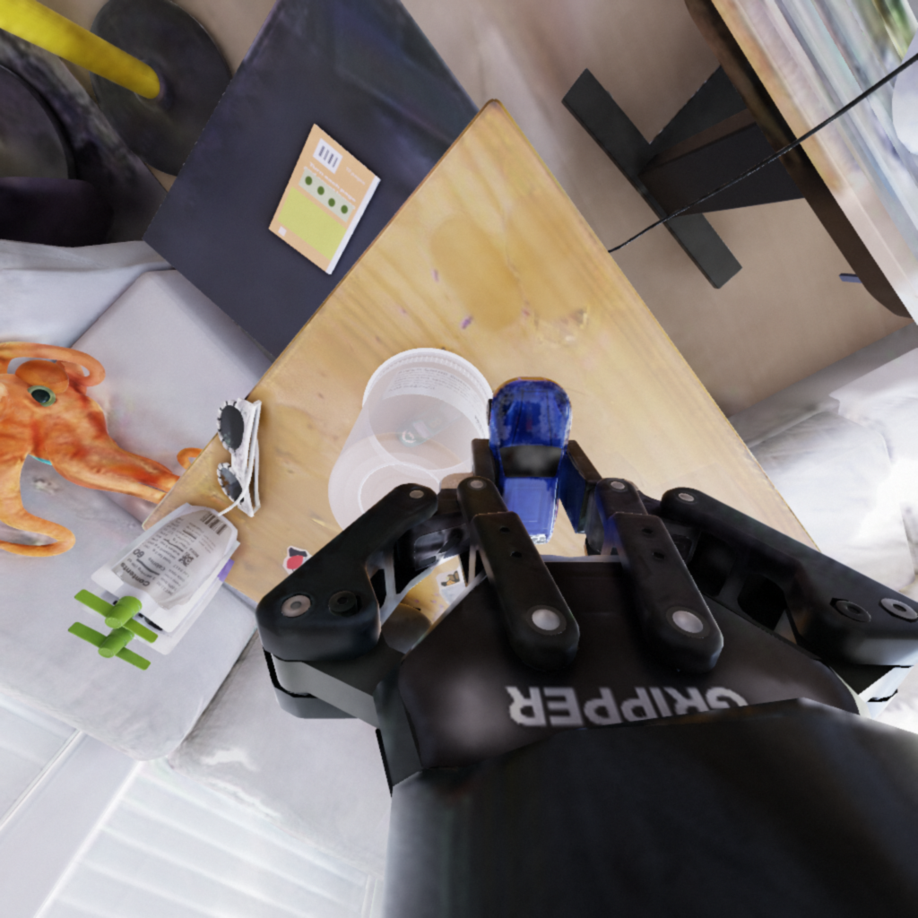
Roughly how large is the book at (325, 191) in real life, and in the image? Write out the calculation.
Physical size ~ 19.3 cm
Edges: (295, 249), (347, 151)
Size in pixels = sqrt((347 - 295)**2 + (249 - 151)**2) = 111 px
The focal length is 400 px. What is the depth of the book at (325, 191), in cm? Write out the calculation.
Depth = focal length * physical size / size in pixels = 400 * 19.3 / 111 = 69.5 cm
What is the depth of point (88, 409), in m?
0.835
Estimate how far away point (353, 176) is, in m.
0.710
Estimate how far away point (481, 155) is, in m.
0.264
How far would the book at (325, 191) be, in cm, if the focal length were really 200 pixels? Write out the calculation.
Depth = focal length * physical size / size in pixels = 200 * 19.3 / 111 = 34.8 cm
